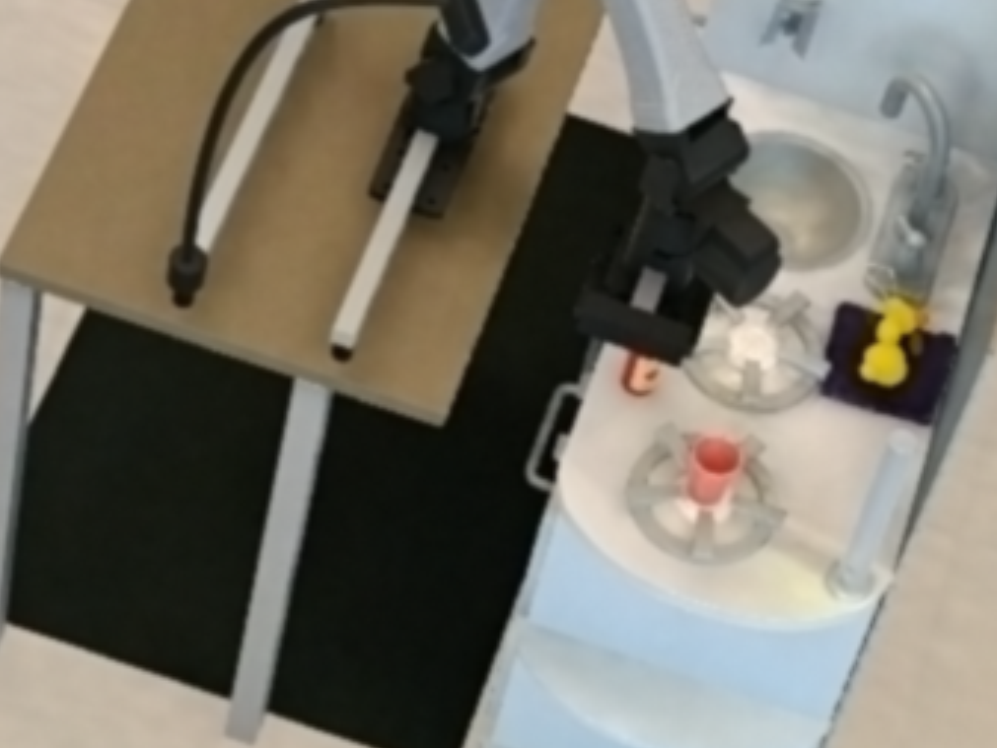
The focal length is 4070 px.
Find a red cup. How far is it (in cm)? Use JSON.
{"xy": [720, 450], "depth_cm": 344.1}
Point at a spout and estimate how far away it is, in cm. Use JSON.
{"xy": [936, 116], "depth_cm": 357.9}
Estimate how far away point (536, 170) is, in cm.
354.3
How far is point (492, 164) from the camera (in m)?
3.538
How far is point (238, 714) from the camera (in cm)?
378.2
